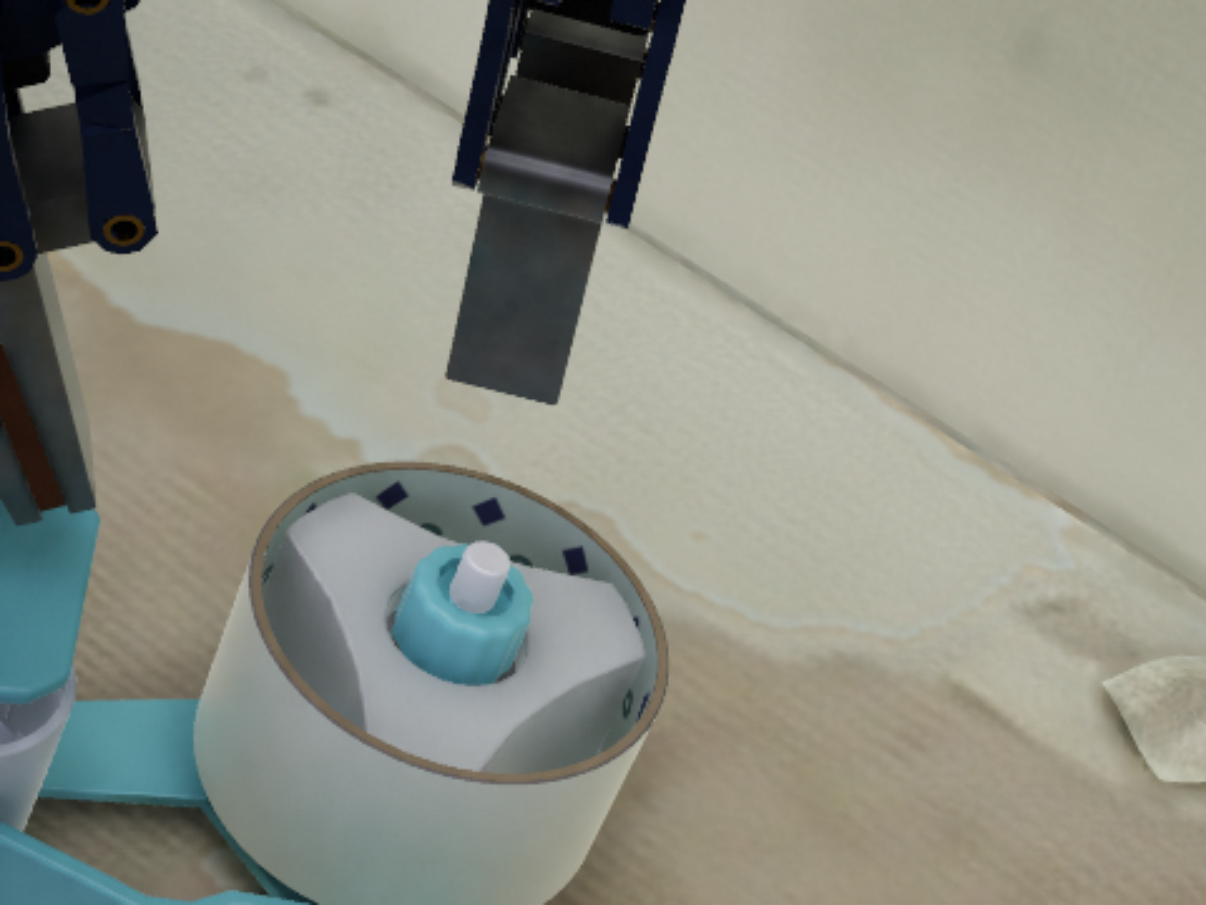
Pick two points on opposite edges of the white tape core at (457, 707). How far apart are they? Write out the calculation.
Physical span ≈ 7.8 cm
Opposite edges: (226, 625), (629, 769)
Span in the image = √((629 − 226)² + (769 − 625)²) = 428 px
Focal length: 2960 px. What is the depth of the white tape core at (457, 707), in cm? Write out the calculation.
Distance from the camera = focal length × physical span ÷ span in the image = 2960 × 7.8 ÷ 428 = 53.9 cm
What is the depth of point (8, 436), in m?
0.48
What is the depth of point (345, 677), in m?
0.54
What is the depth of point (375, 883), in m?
0.54
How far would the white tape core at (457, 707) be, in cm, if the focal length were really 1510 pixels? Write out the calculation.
Distance from the camera = focal length × physical span ÷ span in the image = 1510 × 7.8 ÷ 428 = 27.5 cm
